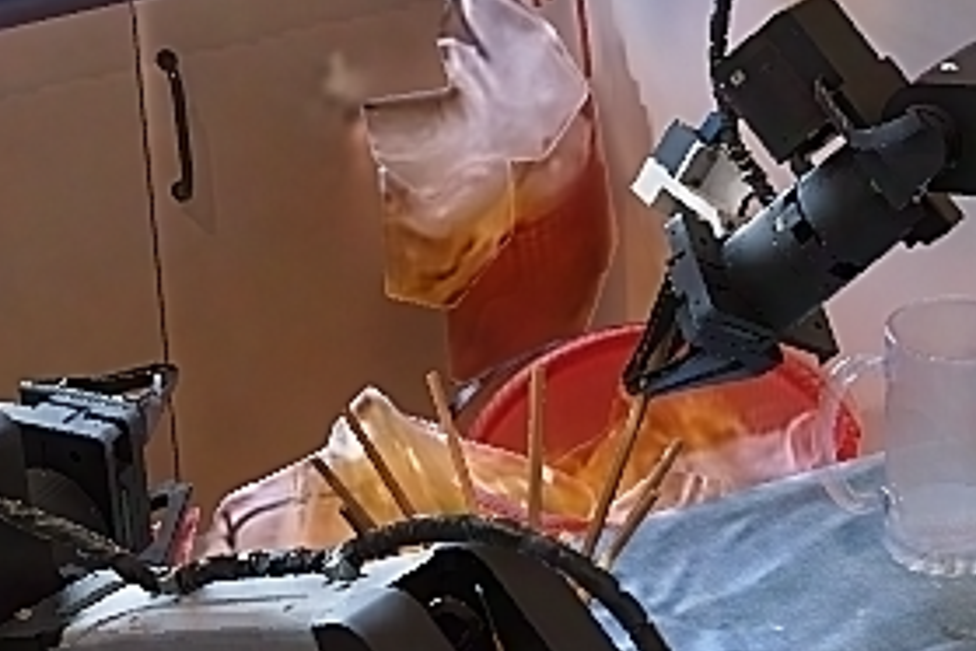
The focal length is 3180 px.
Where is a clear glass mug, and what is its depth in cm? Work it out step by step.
Position in the image: (956, 407)
Edge pixels: (907, 566), (928, 297)
Size in pixels = sqrt((928 - 907)^2 + (566 - 297)^2) = 270 px
Real size ≈ 16.4 cm
Depth = focal length * real size / size in pixels = 3180 * 16.4 / 270 = 193.2 cm
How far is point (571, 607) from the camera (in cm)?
113.3
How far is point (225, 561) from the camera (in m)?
1.189
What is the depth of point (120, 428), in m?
1.372
